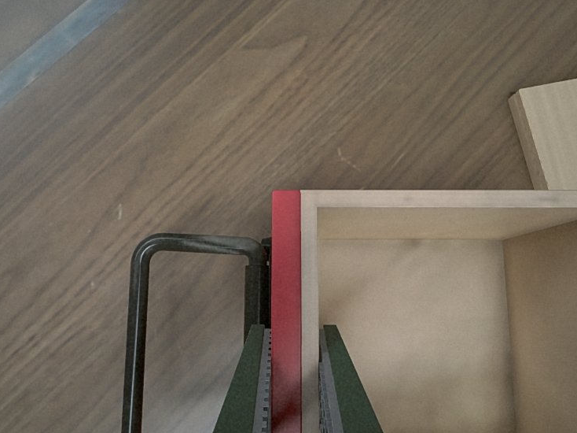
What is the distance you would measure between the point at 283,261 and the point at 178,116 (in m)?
0.16

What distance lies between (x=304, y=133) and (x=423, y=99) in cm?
7.5

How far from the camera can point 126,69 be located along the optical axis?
28.0cm

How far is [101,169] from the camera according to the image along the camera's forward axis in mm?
269

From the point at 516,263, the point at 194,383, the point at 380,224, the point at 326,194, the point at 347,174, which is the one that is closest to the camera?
the point at 326,194

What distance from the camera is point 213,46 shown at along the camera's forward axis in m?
0.28

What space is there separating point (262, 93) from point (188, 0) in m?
0.08

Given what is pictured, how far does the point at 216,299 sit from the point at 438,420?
128 millimetres

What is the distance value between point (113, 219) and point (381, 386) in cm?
17.0

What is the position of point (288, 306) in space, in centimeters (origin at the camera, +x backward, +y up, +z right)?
(-14.7, -2.8, 0.0)

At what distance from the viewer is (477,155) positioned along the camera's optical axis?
276 mm

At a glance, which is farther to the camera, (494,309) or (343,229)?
(494,309)

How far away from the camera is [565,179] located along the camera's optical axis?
0.26m

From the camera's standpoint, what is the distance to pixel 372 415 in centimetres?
11.2

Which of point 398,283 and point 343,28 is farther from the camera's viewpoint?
point 343,28

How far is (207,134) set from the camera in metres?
0.27

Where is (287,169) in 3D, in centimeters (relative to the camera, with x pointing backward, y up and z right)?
(-27.1, 2.7, -0.1)

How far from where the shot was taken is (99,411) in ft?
0.81

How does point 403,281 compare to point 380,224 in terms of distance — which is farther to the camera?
point 403,281

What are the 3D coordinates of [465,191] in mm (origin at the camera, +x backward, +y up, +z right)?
(-154, 8, 58)

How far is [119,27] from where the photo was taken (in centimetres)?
28.5

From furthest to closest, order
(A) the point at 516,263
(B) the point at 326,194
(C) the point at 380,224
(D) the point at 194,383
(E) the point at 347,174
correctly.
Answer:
(E) the point at 347,174
(D) the point at 194,383
(A) the point at 516,263
(C) the point at 380,224
(B) the point at 326,194

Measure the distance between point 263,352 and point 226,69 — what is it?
191 millimetres
